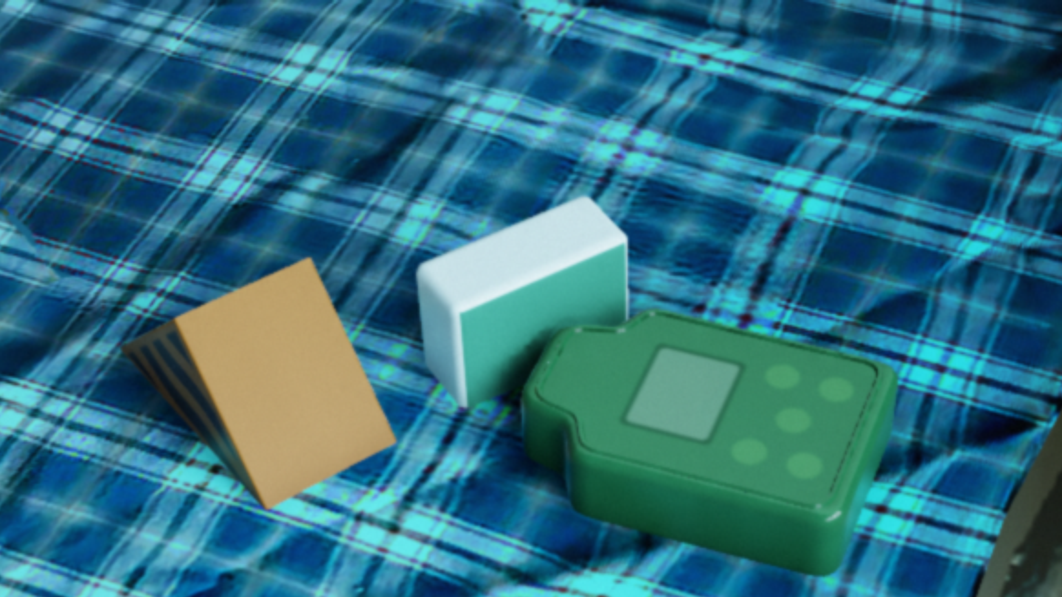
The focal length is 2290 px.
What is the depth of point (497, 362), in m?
0.428
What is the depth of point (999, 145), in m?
0.477
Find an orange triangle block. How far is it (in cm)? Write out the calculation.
Location: (289, 389)
Opposite edges: (213, 299), (308, 488)
Apparent span = sqrt((308 - 213)**2 + (488 - 299)**2) = 212 px
Real span ~ 3.8 cm
Distance from the camera = focal length * real span / apparent span = 2290 * 3.8 / 212 = 41.0 cm
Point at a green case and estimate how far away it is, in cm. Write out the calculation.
Location: (730, 397)
Opposite edges: (523, 385), (875, 476)
Apparent span = sqrt((875 - 523)**2 + (476 - 385)**2) = 364 px
Real span ~ 6.5 cm
Distance from the camera = focal length * real span / apparent span = 2290 * 6.5 / 364 = 40.9 cm
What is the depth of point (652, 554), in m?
0.407
